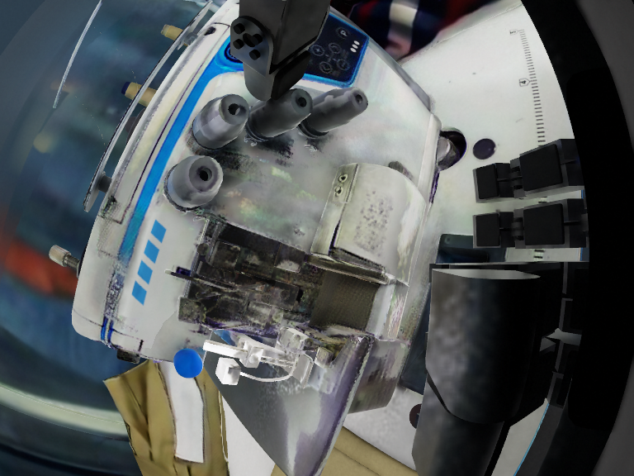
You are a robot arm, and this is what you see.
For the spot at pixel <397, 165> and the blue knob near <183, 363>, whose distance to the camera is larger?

The spot at pixel <397, 165>.

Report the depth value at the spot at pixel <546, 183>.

About 0.107 meters.

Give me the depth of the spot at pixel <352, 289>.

About 0.184 meters.

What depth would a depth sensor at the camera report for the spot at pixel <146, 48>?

About 0.407 meters.

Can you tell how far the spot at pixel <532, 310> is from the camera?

About 0.030 meters.

